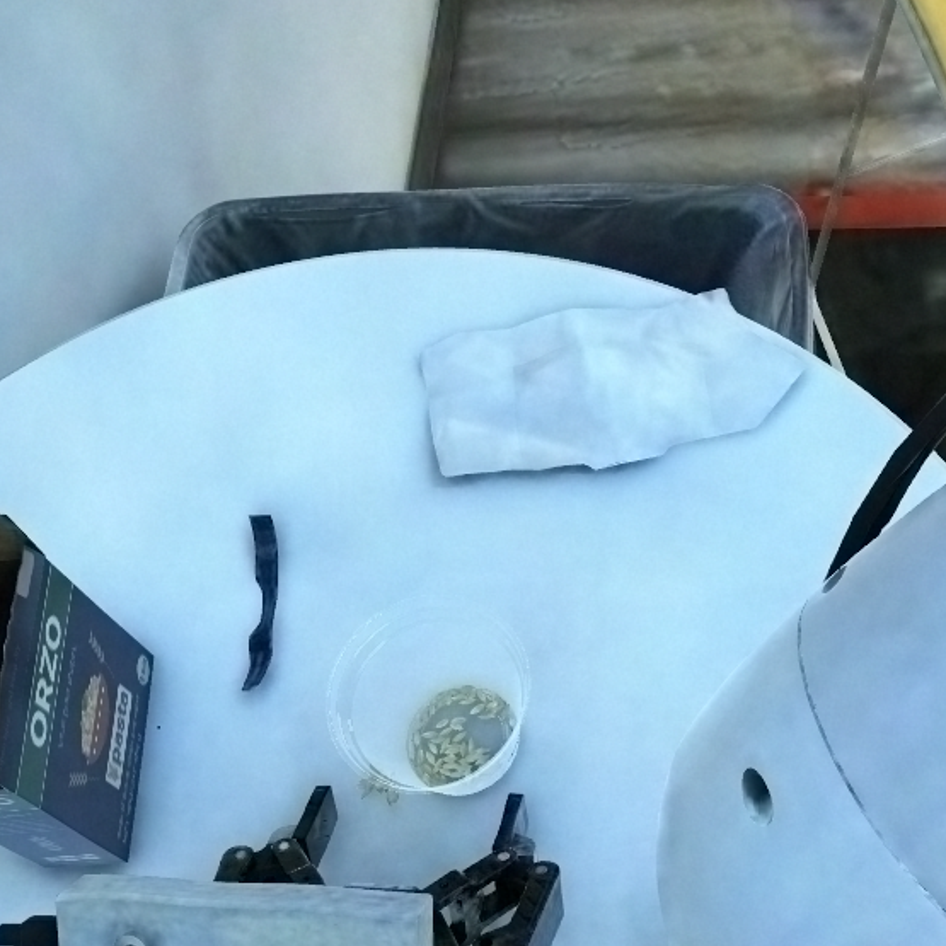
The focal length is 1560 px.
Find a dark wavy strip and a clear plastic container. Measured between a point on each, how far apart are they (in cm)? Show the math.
Dark wavy strip: at (265, 559), depth ≈ 82.5 cm
Clear plastic container: at (370, 694), depth ≈ 74.1 cm
Offset in the image plane ≈ 9.3 cm
Depth offset = 82.5 − 74.1 = 8.4 cm
Distance = √(offset in the image plane² + depth offset²) = √(9.3² + 8.4²) = 12.5 cm
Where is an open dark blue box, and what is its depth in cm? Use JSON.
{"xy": [9, 744], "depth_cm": 65.2}
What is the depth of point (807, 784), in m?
0.31
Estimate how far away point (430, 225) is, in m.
1.33
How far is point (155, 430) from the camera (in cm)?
87.5
